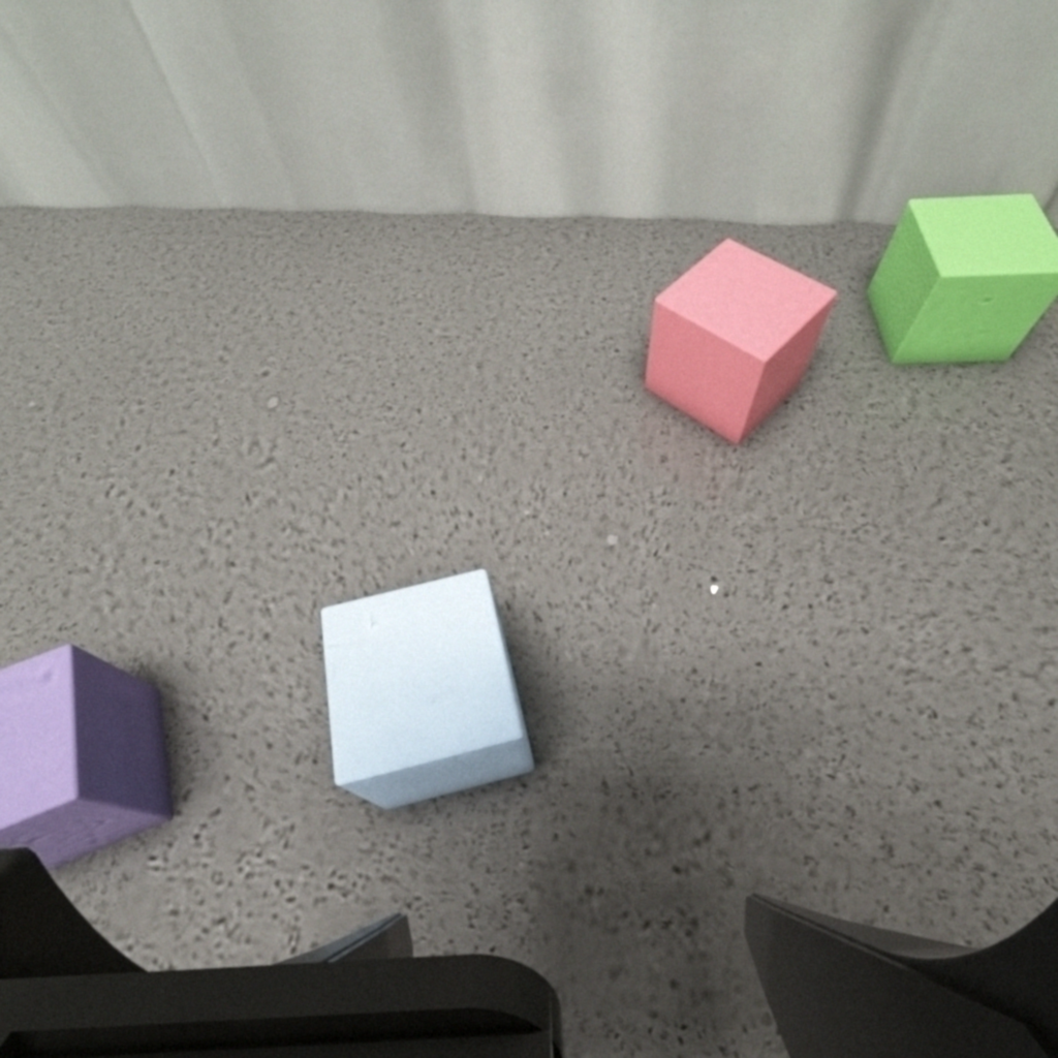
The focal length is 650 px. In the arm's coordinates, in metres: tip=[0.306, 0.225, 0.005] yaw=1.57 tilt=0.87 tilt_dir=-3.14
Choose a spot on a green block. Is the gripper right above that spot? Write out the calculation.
Green block: pixel (999, 271)
Going straight down, the gripper lands at: (577, 916)
Error right in the picture ≈ 0.198 m
Error up in the picture ≈ 0.223 m
Picture right, in the arm's axes = (cos(yaw), sin(yaw)) = (cos(1.57), sin(1.57)) = (0.001, 1.000)
Picture up, in the arm's axes = (-sin(yaw), cos(yaw)) = (-1.000, 0.001)
Move = error right * picture right + error up * picture up = 0.198 * (0.001, 1.000) + 0.223 * (-1.000, 0.001) = (-0.223, 0.198) m
New position = tip + move = (0.306, 0.225) + (-0.223, 0.198) = (0.083, 0.423) m
Distance to move = sqrt((-0.223)^2 + 0.198^2) = 0.298 m
Lined up (within 0.02 m)? 0.298 >= 0.02, so no
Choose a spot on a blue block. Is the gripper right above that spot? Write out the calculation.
Blue block: pixel (424, 688)
Going straight down, the gripper lands at: (577, 916)
Error right in the picture ≈ -0.040 m
Error up in the picture ≈ 0.062 m
Picture right, in the arm's axes = (cos(yaw), sin(yaw)) = (cos(1.57), sin(1.57)) = (0.001, 1.000)
Picture up, in the arm's axes = (-sin(yaw), cos(yaw)) = (-1.000, 0.001)
Move = error right * picture right + error up * picture up = -0.040 * (0.001, 1.000) + 0.062 * (-1.000, 0.001) = (-0.062, -0.040) m
New position = tip + move = (0.306, 0.225) + (-0.062, -0.040) = (0.244, 0.185) m
Distance to move = sqrt((-0.062)^2 + (-0.040)^2) = 0.074 m
Lined up (within 0.02 m)? 0.074 >= 0.02, so no
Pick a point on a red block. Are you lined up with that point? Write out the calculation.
Red block: pixel (746, 361)
Going straight down, the gripper lands at: (577, 916)
Error right in the picture ≈ 0.086 m
Error up in the picture ≈ 0.187 m
Picture right, in the arm's axes = (cos(yaw), sin(yaw)) = (cos(1.57), sin(1.57)) = (0.001, 1.000)
Picture up, in the arm's axes = (-sin(yaw), cos(yaw)) = (-1.000, 0.001)
Move = error right * picture right + error up * picture up = 0.086 * (0.001, 1.000) + 0.187 * (-1.000, 0.001) = (-0.187, 0.086) m
New position = tip + move = (0.306, 0.225) + (-0.187, 0.086) = (0.119, 0.311) m
Distance to move = sqrt((-0.187)^2 + 0.086^2) = 0.206 m
Lined up (within 0.02 m)? 0.206 >= 0.02, so no
